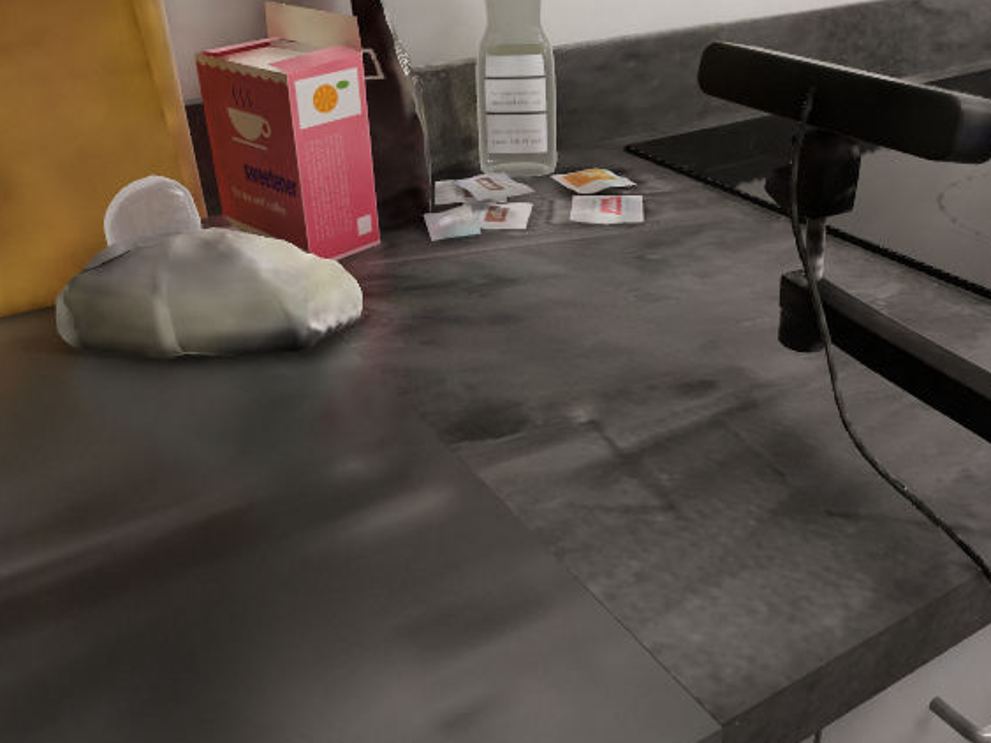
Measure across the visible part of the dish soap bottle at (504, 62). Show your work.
Actual size ≈ 6.8 cm
Endpoints: (477, 62), (554, 62)
Size in pixels = 554 - 477 = 77 px
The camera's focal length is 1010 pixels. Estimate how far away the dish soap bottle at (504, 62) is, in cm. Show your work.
Depth = focal length · actual size / size in pixels = 1010 · 6.8 / 77 = 89.2 cm
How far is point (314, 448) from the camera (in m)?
0.534
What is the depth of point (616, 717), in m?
0.369
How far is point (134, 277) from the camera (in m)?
0.608
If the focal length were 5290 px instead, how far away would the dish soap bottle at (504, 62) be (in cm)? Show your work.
Depth = focal length · actual size / size in pixels = 5290 · 6.8 / 77 = 467.2 cm
